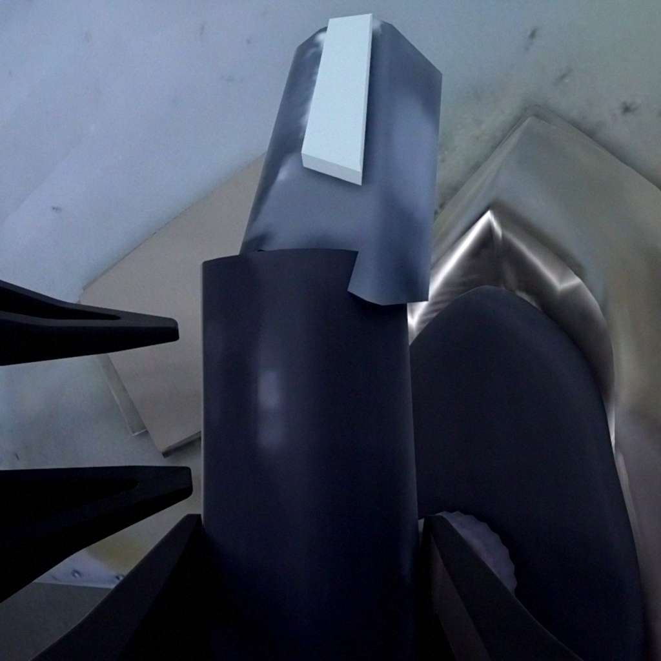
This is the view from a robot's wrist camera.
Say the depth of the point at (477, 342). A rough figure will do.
~15 cm

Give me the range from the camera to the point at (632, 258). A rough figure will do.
~16 cm

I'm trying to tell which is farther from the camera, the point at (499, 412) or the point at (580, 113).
The point at (580, 113)

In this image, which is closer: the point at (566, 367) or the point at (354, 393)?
The point at (354, 393)

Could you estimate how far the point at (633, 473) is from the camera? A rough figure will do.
~14 cm

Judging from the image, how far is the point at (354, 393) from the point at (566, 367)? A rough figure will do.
~7 cm

